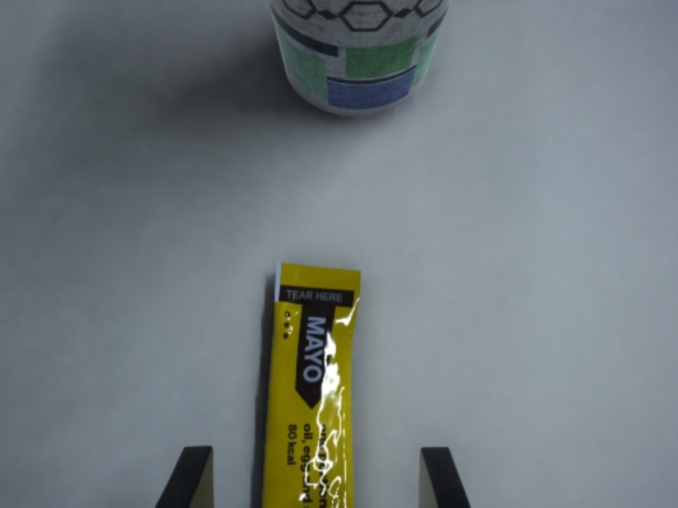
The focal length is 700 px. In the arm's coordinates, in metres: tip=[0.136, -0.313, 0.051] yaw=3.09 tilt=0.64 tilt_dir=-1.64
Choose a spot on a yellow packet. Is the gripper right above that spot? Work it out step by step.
Yellow packet: pixel (327, 307)
Going straight down, the gripper lands at: (319, 498)
Gap right in the picture ≈ 0.002 m
Gap up in the picture ≈ 0.062 m
Picture right, in the arm's axes = (cos(yaw), sin(yaw)) = (cos(3.09), sin(3.09)) = (-0.999, 0.052)
Picture up, in the arm's axes = (-sin(yaw), cos(yaw)) = (-0.052, -0.999)
Move = gap right * picture right + gap up * picture up = 0.002 * (-0.999, 0.052) + 0.062 * (-0.052, -0.999) = (-0.005, -0.062) m
Goal = tip + move = (0.136, -0.313) + (-0.005, -0.062) = (0.131, -0.375) m
Length of the move = sqrt((-0.005)^2 + (-0.062)^2) = 0.062 m
Lined up (within 0.02 m)? 0.062 >= 0.02, so no
